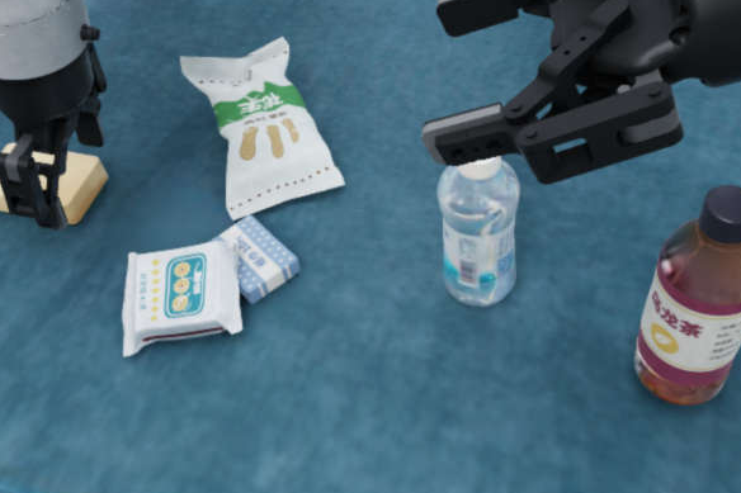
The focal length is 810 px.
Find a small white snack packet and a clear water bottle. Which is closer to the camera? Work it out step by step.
Small white snack packet: at (185, 303), depth ≈ 67.0 cm
Clear water bottle: at (468, 212), depth ≈ 57.2 cm
Depths: 57.2 < 67.0
Closer: clear water bottle
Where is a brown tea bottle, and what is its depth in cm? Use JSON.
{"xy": [699, 273], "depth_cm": 48.5}
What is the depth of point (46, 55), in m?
0.529
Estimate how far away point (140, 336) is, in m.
0.671
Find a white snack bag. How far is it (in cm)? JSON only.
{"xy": [270, 122], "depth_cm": 77.5}
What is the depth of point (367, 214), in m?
0.746
